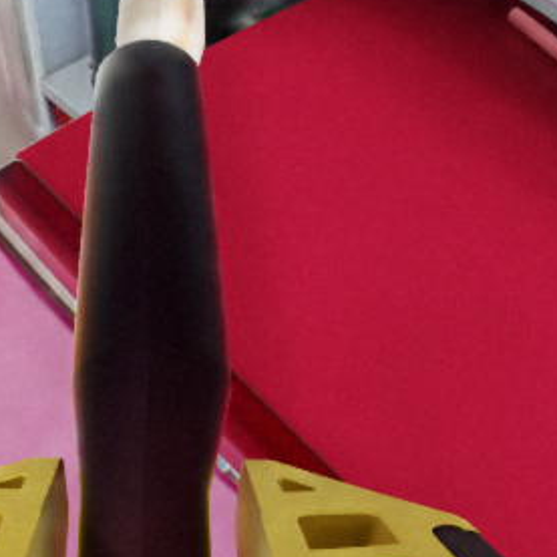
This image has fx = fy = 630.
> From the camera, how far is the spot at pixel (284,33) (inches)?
8.8 inches.
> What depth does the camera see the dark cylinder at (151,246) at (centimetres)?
9.3 centimetres.
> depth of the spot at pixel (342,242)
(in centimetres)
17.3 centimetres.
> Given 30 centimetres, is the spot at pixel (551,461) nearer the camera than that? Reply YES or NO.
YES.
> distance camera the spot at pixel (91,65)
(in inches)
19.7 inches.
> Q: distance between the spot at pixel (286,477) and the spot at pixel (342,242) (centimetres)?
9.6 centimetres.
